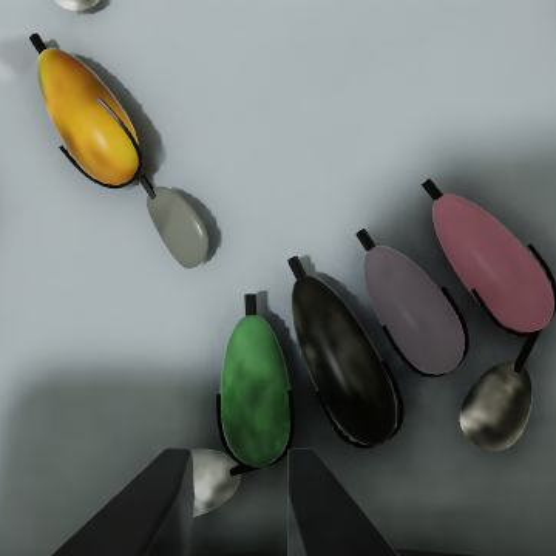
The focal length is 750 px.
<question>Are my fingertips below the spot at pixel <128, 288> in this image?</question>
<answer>Yes.</answer>
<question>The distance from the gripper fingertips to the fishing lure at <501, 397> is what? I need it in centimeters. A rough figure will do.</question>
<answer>About 6 cm from the fishing lure at <501, 397>.</answer>
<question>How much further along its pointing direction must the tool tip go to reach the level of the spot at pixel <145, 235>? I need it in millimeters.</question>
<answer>Still 45 mm.</answer>
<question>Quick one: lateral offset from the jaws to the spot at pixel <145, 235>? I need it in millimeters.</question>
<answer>Roughly 21 mm left for the spot at pixel <145, 235>.</answer>
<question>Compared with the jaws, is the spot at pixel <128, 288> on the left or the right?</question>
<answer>Left, as far as I can tell.</answer>
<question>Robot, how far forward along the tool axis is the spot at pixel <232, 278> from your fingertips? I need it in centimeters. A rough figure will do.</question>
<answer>Approximately 4 cm.</answer>
